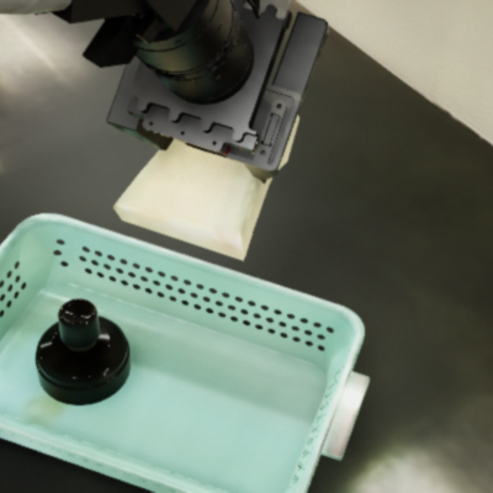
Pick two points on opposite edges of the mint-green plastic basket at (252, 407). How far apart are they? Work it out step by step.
Real span ≈ 17.1 cm
Edges: (116, 478), (188, 256)
Span in pixels = sqrt((188 - 116)^2 + (478 - 256)^2) = 233 px
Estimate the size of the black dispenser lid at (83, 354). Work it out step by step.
Real span ≈ 6.8 cm
Edges: (48, 395), (114, 321)
Span in pixels = sqrt((114 - 48)^2 + (395 - 321)^2) = 99 px
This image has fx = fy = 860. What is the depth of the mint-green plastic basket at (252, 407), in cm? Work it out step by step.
Depth = focal length * real span / span in pixels = 860 * 17.1 / 233 = 63.1 cm
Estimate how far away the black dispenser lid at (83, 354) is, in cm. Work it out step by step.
Depth = focal length * real span / span in pixels = 860 * 6.8 / 99 = 59.1 cm
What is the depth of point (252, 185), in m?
0.564
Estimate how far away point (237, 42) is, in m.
0.461
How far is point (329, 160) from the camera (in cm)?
85.3
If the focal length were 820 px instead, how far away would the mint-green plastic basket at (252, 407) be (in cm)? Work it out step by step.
Depth = focal length * real span / span in pixels = 820 * 17.1 / 233 = 60.2 cm
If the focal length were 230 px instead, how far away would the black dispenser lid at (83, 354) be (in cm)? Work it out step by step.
Depth = focal length * real span / span in pixels = 230 * 6.8 / 99 = 15.8 cm
